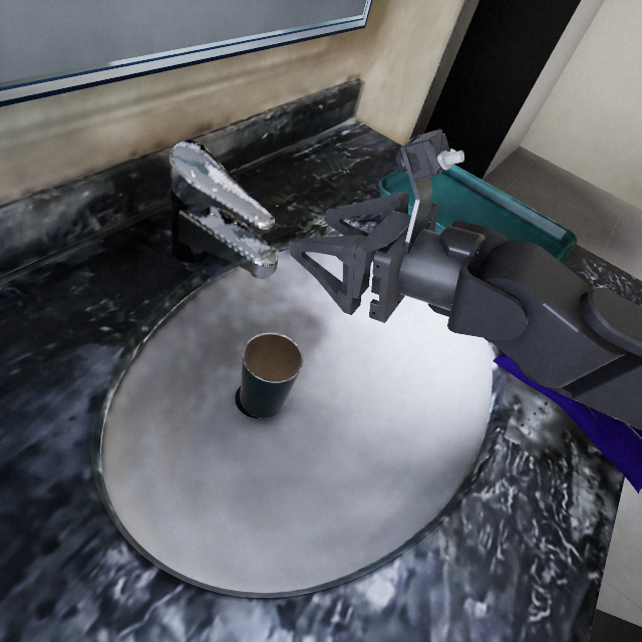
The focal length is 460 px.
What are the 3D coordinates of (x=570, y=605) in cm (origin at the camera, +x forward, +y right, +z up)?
(37.2, 20.2, -23.0)

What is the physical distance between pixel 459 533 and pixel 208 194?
1.242ft

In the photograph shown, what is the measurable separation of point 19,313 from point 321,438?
37.0 cm

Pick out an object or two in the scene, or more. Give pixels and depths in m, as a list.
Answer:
- silver tap lever (194, 161): 0.444 m
- dark teal cup (269, 389): 0.553 m

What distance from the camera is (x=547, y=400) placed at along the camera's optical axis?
1.676 ft

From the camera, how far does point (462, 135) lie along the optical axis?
204.1cm

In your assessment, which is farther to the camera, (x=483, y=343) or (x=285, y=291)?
(x=285, y=291)

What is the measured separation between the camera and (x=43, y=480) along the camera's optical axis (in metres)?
0.344

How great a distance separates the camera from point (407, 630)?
1.097ft

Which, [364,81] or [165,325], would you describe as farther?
[364,81]

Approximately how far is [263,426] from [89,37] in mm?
453

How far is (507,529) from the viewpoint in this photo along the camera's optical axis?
1.320 feet

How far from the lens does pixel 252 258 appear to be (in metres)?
0.455

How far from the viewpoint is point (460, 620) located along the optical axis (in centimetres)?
34.7

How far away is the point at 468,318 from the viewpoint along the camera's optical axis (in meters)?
0.342

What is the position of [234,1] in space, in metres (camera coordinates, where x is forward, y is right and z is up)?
(0.424, -0.080, 0.294)

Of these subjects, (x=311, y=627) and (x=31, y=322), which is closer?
(x=311, y=627)

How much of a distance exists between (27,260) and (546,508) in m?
0.555
